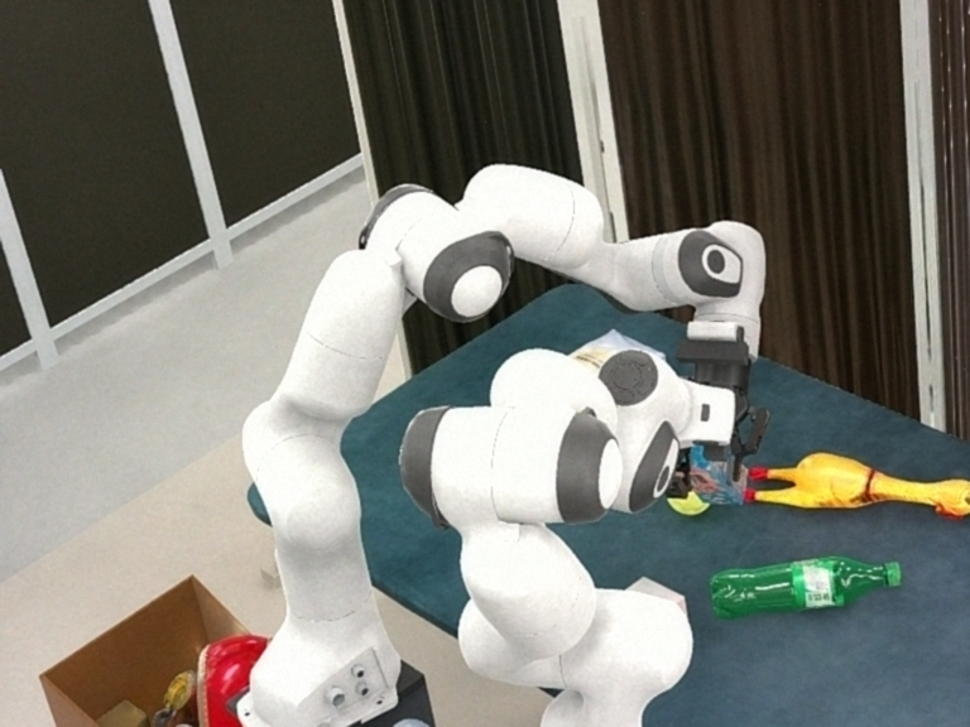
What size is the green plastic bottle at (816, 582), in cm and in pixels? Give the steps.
True span ~ 22.9 cm
Endpoints: (712, 596), (887, 574)
Span in pixels = sqrt((887 - 712)**2 + (596 - 574)**2) = 176 px
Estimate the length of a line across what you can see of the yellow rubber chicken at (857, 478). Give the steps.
True span ~ 6.2 cm
Endpoints: (856, 507), (859, 462)
Span in pixels = sqrt((859 - 856)**2 + (507 - 462)**2) = 45 px
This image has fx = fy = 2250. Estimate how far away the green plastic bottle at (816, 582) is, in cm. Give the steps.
Depth = focal length * true span / span in pixels = 2250 * 22.9 / 176 = 292.8 cm
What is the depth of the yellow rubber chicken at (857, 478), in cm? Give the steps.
Depth = focal length * true span / span in pixels = 2250 * 6.2 / 45 = 310.0 cm
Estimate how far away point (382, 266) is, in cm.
265.4
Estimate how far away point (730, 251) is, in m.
2.917
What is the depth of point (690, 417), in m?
2.617
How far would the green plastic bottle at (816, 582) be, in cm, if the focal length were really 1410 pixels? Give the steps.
Depth = focal length * true span / span in pixels = 1410 * 22.9 / 176 = 183.5 cm
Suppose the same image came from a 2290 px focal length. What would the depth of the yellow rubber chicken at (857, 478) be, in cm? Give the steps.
Depth = focal length * true span / span in pixels = 2290 * 6.2 / 45 = 315.5 cm
